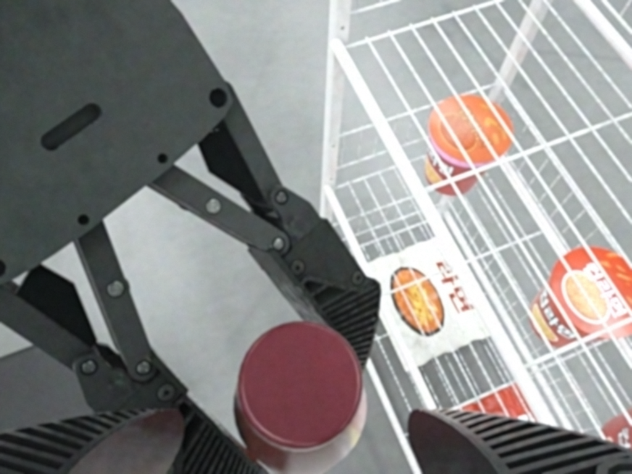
Compute the depth of the white wire rack at column 342, row 64 in camera coordinates. Use meters. No need to be exact.
0.50 meters

i need the depth for the spot at column 504, row 252
Use meters. No need to be exact.
1.06 meters

What's the difference between how far the spot at column 608, row 44 is and how far the spot at column 152, row 264 is from the camera? Use meters. No need to be exact.
0.24 meters

What's the depth to the spot at column 327, row 255? Use meters. No need to be exact.
0.19 meters

nearer the camera? the spot at column 516, row 70 or the spot at column 245, row 161
the spot at column 245, row 161

